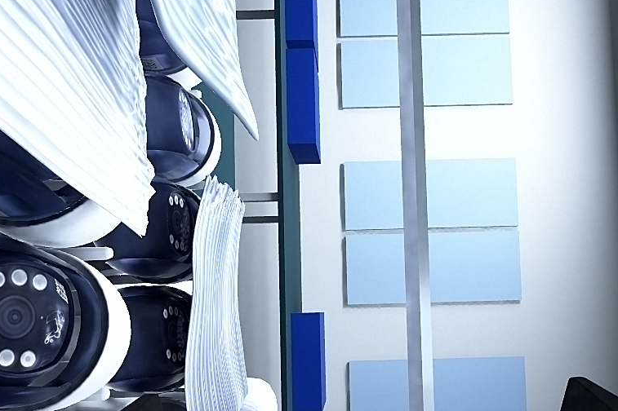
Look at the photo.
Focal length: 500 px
In this wrist-cam shot, is the ribbed packaging bag @ column 207, row 49 on the left or the right side of the fingers? Left
In this wrist-cam shot, is the spot at column 87, row 251 on the left or the right side of the fingers? Left
In this wrist-cam shot, is the spot at column 95, row 110 on the left or the right side of the fingers? Left
In this wrist-cam shot, is the spot at column 202, row 255 on the left or the right side of the fingers? Left
How much more forward travel do the fingers need to be level with the spot at column 95, row 110? Around 8.6 in
